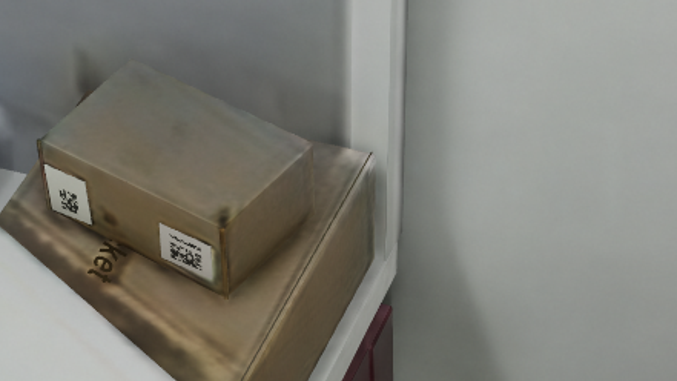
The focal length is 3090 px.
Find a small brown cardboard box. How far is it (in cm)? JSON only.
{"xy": [184, 145], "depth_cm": 169.6}
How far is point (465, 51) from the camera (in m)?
1.770
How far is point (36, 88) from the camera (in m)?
1.837
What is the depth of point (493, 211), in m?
1.836
